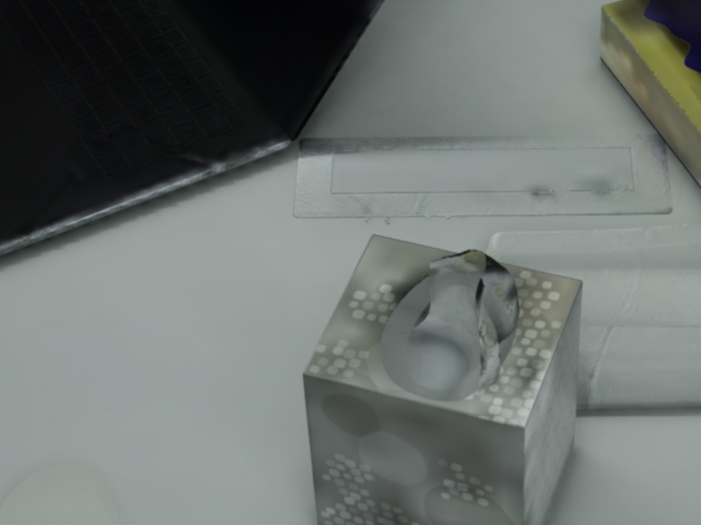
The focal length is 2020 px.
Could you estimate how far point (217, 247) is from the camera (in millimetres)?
1264

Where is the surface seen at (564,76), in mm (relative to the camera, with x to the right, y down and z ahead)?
(145, -126, 1364)

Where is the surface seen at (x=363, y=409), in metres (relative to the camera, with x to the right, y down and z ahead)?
(0.007, 0.074, 1.011)

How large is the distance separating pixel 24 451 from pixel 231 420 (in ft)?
0.39

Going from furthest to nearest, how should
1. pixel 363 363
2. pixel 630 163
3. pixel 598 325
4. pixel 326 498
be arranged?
pixel 630 163 > pixel 598 325 > pixel 326 498 > pixel 363 363

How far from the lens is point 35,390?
1186 mm

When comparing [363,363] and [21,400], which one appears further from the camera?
[21,400]

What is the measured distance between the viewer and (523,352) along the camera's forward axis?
1011 mm

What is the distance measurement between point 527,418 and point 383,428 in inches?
3.08

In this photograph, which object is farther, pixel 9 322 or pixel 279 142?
pixel 279 142

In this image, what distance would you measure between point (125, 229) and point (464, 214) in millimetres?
214

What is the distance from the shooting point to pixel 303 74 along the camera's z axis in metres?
1.31

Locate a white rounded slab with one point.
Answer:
[75,508]

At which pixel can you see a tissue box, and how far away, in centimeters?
(401, 354), 101.6 centimeters

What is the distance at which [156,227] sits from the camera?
4.195 feet

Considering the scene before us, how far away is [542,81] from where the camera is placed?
1.36m

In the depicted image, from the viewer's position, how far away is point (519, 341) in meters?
1.02

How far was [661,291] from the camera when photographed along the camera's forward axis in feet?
3.92

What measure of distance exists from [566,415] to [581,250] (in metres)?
0.16
